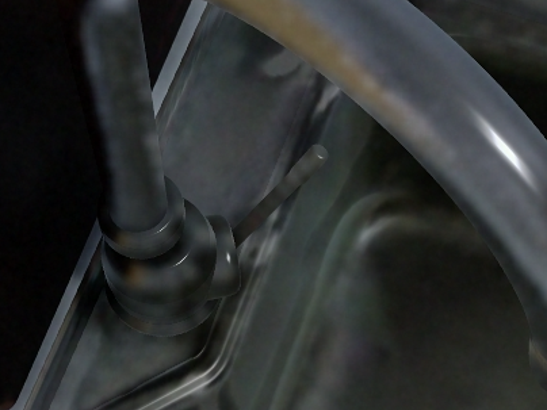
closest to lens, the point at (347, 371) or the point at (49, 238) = The point at (49, 238)
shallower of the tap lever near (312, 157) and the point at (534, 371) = The point at (534, 371)
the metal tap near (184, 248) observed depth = 510 mm
